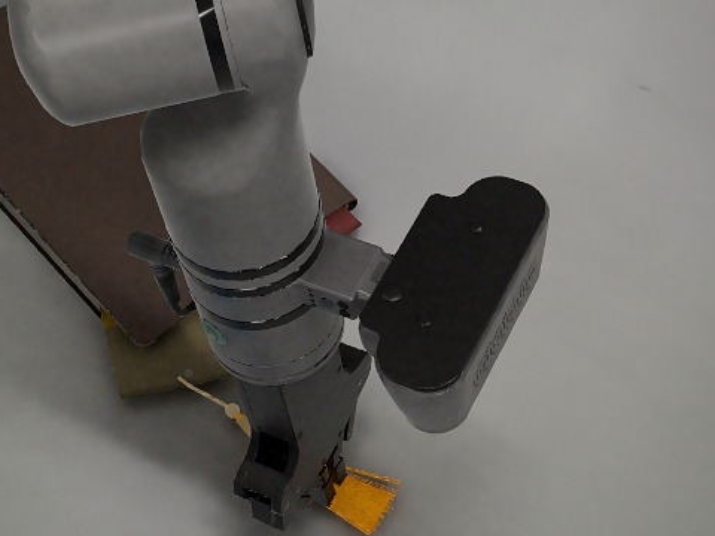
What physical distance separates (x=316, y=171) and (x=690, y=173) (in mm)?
216

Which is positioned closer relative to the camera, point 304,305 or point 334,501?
point 304,305

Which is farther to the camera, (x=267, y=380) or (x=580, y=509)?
(x=580, y=509)

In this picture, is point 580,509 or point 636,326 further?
point 636,326

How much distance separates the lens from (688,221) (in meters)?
0.844

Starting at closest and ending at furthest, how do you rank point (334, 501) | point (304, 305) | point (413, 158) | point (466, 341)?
1. point (466, 341)
2. point (304, 305)
3. point (334, 501)
4. point (413, 158)

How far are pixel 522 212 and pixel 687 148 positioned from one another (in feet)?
1.102

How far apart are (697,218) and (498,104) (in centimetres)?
13.0

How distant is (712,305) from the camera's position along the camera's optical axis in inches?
32.24

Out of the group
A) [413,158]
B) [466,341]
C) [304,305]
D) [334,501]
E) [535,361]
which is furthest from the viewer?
[413,158]

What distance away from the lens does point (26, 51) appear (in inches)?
17.70

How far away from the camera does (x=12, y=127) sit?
0.801m

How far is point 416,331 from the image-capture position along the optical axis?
1.760 ft

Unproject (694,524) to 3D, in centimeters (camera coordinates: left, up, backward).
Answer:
(-16.9, -12.9, -75.7)

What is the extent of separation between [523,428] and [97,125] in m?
0.276

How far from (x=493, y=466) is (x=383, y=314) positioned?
242 mm

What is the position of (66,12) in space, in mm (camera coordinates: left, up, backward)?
(85, 75, -446)

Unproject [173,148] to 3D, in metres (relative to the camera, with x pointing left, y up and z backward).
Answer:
(0.062, 0.040, -0.509)

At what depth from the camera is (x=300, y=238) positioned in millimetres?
545

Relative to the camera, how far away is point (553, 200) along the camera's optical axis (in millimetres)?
841

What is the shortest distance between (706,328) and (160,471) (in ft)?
0.986

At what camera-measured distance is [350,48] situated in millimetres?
877

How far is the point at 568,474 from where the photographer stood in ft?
2.505
